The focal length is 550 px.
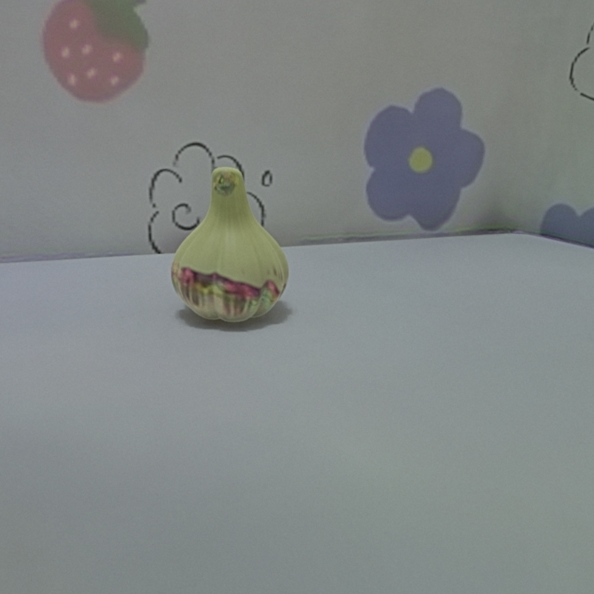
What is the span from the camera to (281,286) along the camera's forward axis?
287 mm

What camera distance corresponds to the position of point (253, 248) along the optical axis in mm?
277

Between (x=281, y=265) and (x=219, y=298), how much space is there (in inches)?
1.49

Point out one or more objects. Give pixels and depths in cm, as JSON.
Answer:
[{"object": "pale yellow garlic bulb", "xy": [239, 278], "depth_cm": 26.9}]

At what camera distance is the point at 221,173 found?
10.60 inches

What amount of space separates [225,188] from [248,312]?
0.06 meters

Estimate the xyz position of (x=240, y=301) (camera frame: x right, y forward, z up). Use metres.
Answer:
(-0.028, 0.273, -0.002)

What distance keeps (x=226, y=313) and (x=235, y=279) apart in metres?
0.02

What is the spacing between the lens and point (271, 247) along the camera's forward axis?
28.5 cm

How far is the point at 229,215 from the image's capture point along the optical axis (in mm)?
277

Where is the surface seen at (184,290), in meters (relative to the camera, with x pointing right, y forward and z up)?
(-0.056, 0.277, 0.003)

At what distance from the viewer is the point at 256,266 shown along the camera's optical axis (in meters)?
0.27

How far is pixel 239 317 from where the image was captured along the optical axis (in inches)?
11.06

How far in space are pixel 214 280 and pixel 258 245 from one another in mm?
29

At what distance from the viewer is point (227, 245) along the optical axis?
273 millimetres
